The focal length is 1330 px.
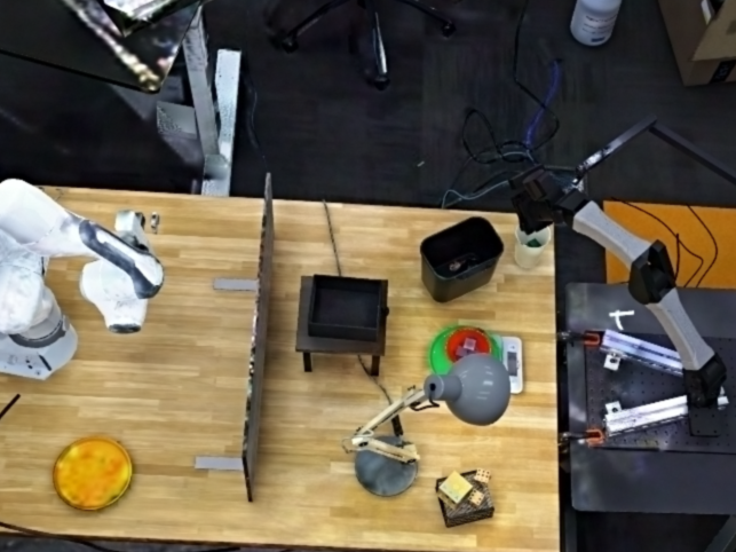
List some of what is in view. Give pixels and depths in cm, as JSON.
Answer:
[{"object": "yellow plate", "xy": [89, 483], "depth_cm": 305.8}, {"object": "lamp", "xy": [388, 474], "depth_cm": 308.7}, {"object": "dark board", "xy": [248, 451], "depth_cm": 287.5}]

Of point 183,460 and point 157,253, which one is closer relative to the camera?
point 183,460

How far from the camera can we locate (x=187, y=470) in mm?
3096

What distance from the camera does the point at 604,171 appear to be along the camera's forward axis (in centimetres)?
437.8

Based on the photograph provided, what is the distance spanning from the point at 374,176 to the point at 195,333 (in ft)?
4.120

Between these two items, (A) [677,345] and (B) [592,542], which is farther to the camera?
(B) [592,542]

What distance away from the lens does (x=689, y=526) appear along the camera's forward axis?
3.806m

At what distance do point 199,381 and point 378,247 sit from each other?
0.568 m

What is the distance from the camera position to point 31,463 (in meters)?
3.095

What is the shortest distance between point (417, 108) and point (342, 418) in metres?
1.606

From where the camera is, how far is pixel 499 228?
3426 millimetres

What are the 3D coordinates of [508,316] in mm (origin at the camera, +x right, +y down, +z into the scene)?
(350, 101, 3306)

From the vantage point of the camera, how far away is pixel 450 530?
119.72 inches

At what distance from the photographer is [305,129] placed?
174.05 inches

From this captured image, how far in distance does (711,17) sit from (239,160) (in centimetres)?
158.7

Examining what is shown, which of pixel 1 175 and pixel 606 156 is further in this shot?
pixel 1 175

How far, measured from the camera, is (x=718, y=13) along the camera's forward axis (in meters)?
4.198

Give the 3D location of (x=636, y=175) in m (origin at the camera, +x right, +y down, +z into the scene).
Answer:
(0.889, -0.331, 4.373)
